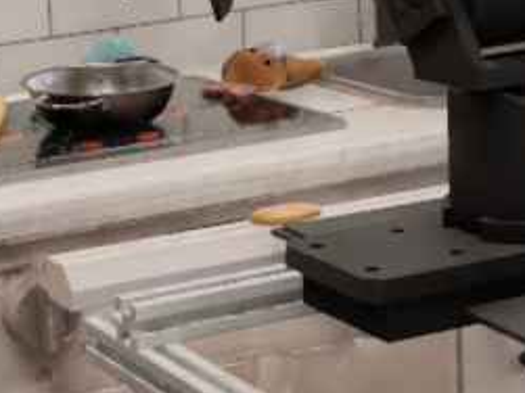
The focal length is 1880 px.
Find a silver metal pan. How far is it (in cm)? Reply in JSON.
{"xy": [80, 88], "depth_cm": 118.7}
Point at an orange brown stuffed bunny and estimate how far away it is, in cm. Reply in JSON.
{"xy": [279, 74], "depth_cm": 121.9}
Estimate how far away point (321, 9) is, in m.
1.36
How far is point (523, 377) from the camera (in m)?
1.15
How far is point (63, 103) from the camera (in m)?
1.11
